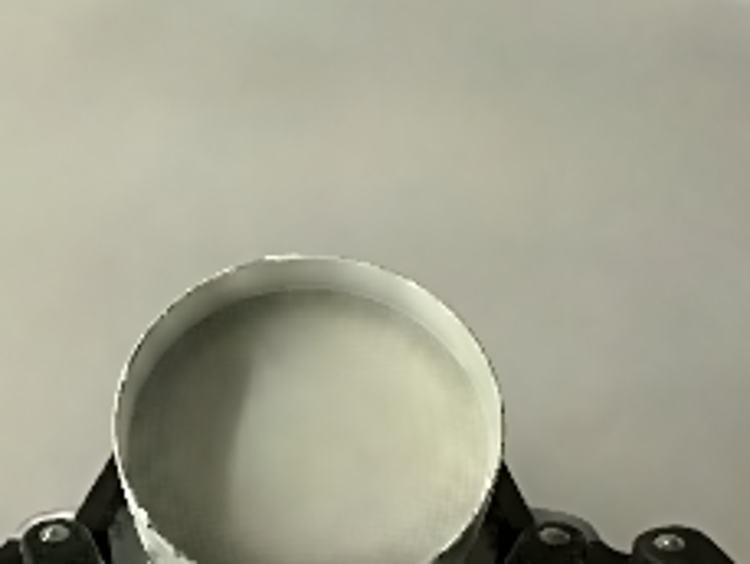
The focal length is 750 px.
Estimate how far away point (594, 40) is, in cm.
37.0
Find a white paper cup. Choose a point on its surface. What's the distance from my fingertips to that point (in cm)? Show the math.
Where the fingertips would meet: at (307, 477), depth ≈ 16.3 cm
White paper cup: at (263, 536), depth ≈ 10.9 cm
Ahead = object depth - fingertip depth = 10.9 - 16.3 = -5.4 cm
Right of the fingertips ≈ -0.6 cm
Down from the fingertips ≈ -0.7 cm
Straight-line distance = √(ahead² + right² + down²) = √((-5.4)² + (-0.6)² + (-0.7)²) = 5.5 cm
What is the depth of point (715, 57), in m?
0.367
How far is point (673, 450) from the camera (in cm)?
22.3
